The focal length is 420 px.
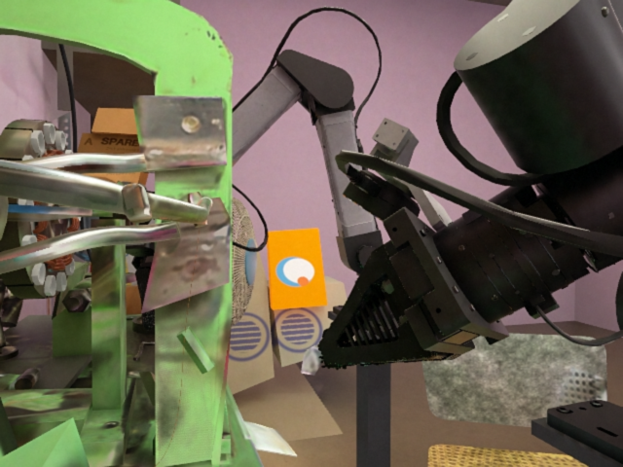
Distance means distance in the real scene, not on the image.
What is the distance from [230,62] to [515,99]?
196 millimetres

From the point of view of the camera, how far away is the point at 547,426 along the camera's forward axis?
34.4cm

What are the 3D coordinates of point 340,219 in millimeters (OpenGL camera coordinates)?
(46, 23, -674)

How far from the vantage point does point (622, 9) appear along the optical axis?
0.175 m

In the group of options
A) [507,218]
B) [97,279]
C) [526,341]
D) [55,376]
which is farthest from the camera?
[526,341]

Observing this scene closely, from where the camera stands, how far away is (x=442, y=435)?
1.851 meters

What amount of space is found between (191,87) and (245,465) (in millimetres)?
266

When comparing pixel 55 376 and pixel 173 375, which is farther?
pixel 55 376

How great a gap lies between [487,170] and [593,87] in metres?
0.062

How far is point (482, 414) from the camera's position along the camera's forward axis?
109.5 centimetres

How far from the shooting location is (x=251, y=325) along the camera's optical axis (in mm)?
2077

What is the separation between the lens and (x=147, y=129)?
272 mm

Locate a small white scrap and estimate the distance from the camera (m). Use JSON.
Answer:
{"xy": [313, 359], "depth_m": 0.273}

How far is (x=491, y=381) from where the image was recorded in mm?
1063

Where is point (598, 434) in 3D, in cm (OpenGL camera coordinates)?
(21.1, -14.8, -31.1)

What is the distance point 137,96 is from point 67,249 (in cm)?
10.5

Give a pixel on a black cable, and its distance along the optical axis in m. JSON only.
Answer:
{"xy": [61, 45], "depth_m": 0.529}

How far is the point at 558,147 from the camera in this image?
17.1 centimetres

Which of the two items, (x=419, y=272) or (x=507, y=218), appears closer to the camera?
(x=507, y=218)
